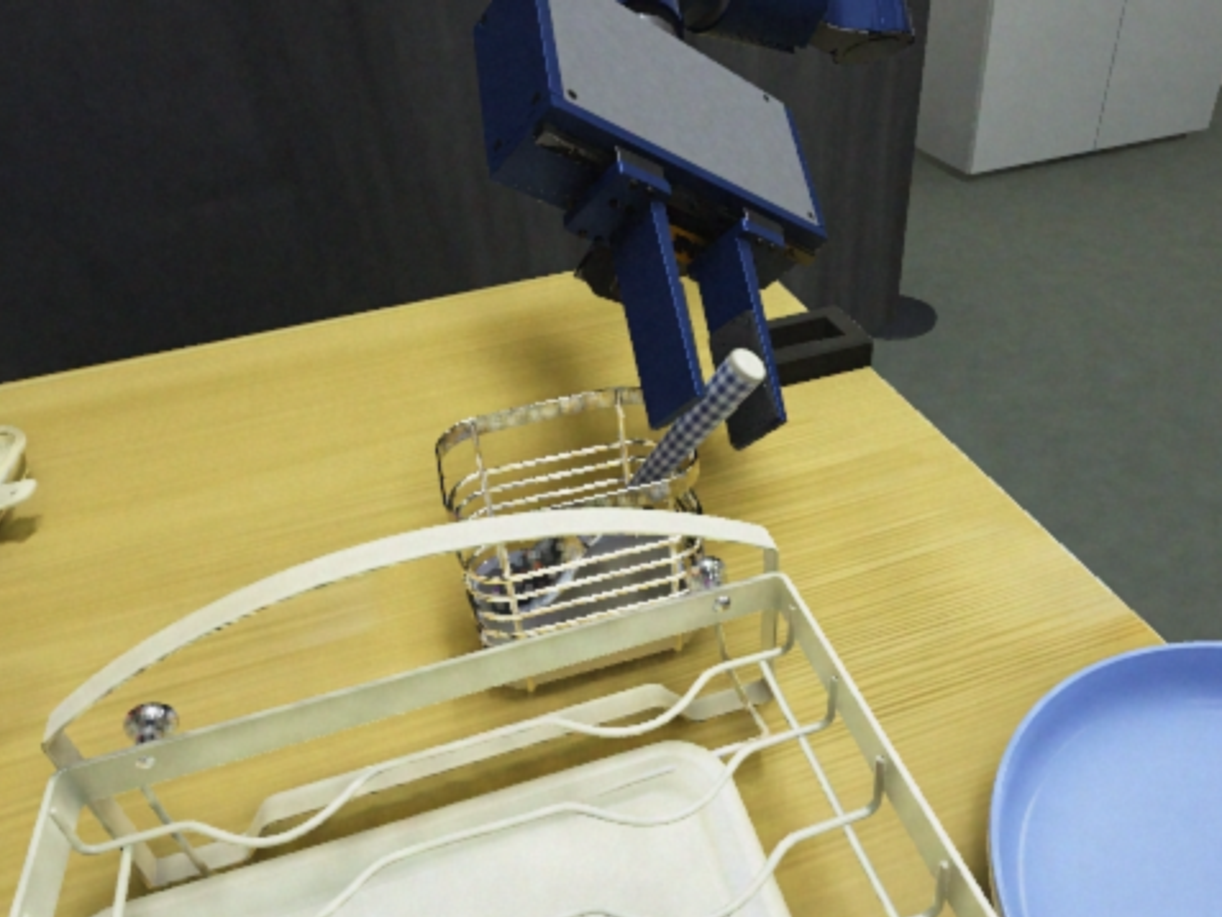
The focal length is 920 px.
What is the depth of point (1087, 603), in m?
0.430
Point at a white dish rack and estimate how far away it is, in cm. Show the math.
Location: (272, 728)
Edges: (51, 714), (871, 714)
Apparent size = 871 - 51 = 820 px
Physical size ~ 25.3 cm
Distance from the camera = focal length * physical size / apparent size = 920 * 25.3 / 820 = 28.4 cm
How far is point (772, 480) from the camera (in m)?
0.520
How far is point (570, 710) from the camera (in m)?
0.370
